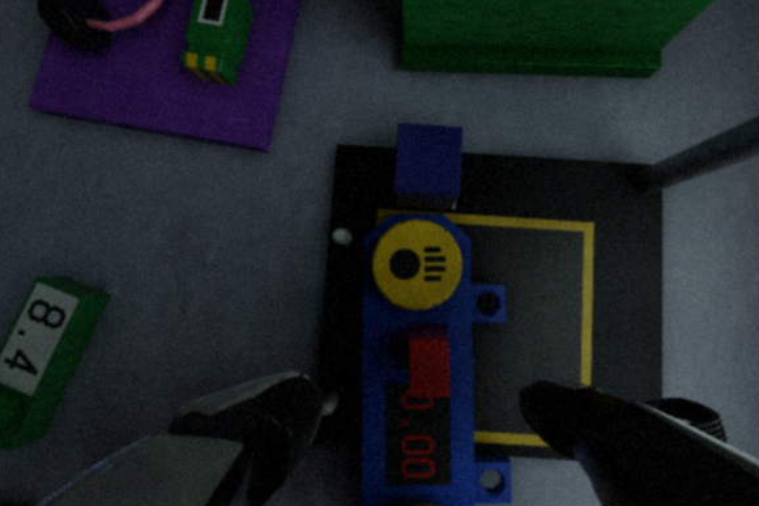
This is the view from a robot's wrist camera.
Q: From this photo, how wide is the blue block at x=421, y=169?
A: Around 0.028m
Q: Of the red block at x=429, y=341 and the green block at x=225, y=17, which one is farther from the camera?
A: The green block
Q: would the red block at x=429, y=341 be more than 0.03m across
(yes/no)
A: No
